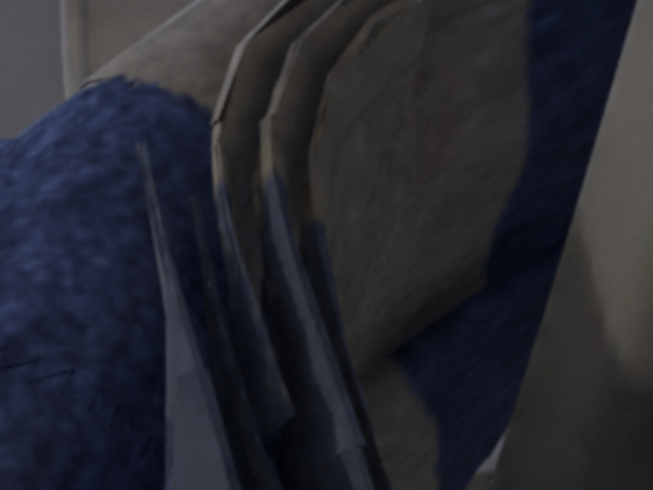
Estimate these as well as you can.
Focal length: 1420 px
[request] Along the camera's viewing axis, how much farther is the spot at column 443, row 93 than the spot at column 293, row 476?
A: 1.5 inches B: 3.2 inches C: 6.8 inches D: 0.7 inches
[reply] A
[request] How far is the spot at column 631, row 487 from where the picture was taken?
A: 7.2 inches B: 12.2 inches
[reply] A
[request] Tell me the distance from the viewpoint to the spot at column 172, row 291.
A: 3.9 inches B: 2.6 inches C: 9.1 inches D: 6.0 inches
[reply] D
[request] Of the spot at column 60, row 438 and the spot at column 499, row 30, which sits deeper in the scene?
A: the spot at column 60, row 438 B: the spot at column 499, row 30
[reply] B
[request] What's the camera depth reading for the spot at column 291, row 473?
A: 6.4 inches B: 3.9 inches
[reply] A
